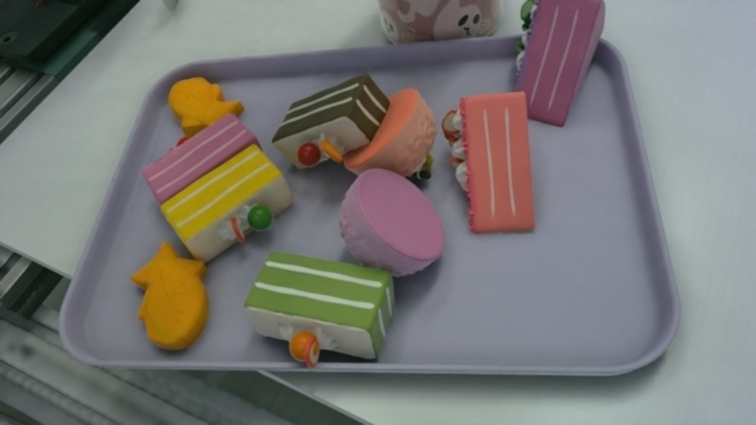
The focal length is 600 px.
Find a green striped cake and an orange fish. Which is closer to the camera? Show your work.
Green striped cake: pixel (322, 316), depth ≈ 27.5 cm
Orange fish: pixel (177, 307), depth ≈ 31.2 cm
Depths: 27.5 < 31.2
Answer: green striped cake
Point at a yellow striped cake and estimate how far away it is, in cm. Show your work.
Pixel: (240, 192)
Edges: (180, 238), (281, 173)
Span in pixels = sqrt((281 - 180)^2 + (238 - 173)^2) = 120 px
Real span ≈ 6.4 cm
Distance = focal length * real span / span in pixels = 600 * 6.4 / 120 = 32.0 cm
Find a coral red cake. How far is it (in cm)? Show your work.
Pixel: (499, 188)
Edges: (482, 94), (493, 232)
Span in pixels = sqrt((493 - 482)^2 + (232 - 94)^2) = 138 px
Real span ≈ 7.3 cm
Distance = focal length * real span / span in pixels = 600 * 7.3 / 138 = 31.7 cm
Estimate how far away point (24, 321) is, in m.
0.406
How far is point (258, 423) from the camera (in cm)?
33.1
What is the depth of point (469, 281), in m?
0.308
